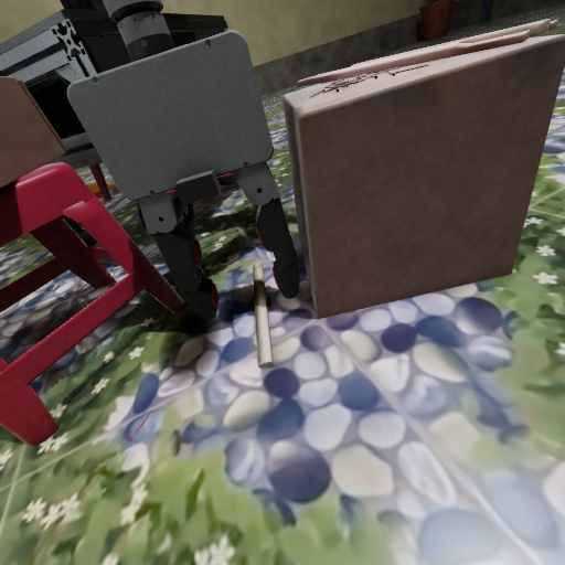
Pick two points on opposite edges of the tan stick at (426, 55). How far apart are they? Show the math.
Actual size ≈ 24.0 cm
Edges: (319, 78), (529, 35)
Apparent size = √((529 − 319)² + (78 − 35)²) = 214 px
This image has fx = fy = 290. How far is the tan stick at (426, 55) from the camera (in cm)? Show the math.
Depth = focal length × actual size / apparent size = 290 × 24.0 / 214 = 32.5 cm
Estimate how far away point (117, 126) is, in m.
0.283
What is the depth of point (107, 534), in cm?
26.2
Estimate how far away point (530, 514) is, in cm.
20.5
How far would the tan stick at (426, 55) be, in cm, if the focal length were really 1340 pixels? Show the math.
Depth = focal length × actual size / apparent size = 1340 × 24.0 / 214 = 150.3 cm
